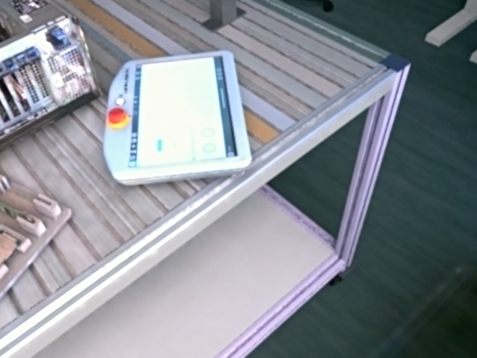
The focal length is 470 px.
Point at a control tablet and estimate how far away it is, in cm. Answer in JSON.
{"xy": [199, 117], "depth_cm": 78.7}
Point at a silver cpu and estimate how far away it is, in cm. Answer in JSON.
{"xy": [0, 240], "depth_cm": 67.9}
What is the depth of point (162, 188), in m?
0.74
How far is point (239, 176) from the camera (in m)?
0.76
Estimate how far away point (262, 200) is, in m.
1.54
